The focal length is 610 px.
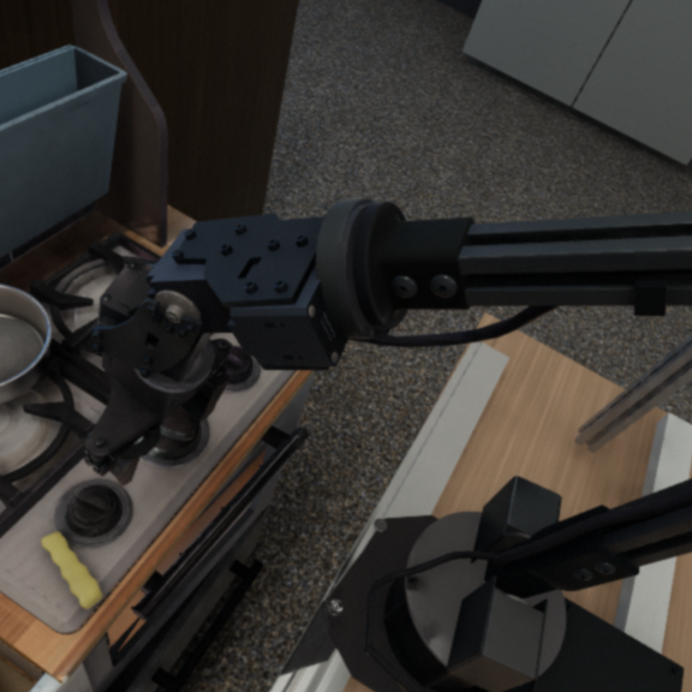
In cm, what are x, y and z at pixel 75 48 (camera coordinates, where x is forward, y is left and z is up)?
(48.8, 21.3, 23.3)

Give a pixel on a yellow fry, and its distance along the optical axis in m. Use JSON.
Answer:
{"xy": [51, 544], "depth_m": 0.389}

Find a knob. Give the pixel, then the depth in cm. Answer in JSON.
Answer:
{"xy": [85, 515], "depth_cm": 40.4}

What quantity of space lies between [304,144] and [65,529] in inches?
58.53

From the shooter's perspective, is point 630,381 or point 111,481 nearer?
point 111,481

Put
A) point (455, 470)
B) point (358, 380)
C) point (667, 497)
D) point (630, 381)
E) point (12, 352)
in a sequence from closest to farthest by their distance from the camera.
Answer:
point (667, 497) < point (12, 352) < point (455, 470) < point (358, 380) < point (630, 381)

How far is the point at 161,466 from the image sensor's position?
451 millimetres

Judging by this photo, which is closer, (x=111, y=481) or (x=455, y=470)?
(x=111, y=481)

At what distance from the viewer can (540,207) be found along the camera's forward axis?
1819 millimetres

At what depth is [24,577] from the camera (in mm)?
386

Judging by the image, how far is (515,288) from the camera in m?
0.194

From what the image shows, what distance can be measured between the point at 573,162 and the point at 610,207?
8.85 inches

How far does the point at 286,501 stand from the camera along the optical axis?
1.042 meters

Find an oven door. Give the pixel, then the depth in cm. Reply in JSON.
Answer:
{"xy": [185, 630], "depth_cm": 75.6}

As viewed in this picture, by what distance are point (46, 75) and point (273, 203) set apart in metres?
1.065

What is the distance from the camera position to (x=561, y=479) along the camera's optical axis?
549 mm

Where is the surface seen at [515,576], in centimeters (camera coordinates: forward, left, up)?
(32.5, -9.1, -12.3)

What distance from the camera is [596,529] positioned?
0.928 feet

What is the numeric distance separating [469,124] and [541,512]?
1.892 meters

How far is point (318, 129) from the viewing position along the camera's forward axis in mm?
1793
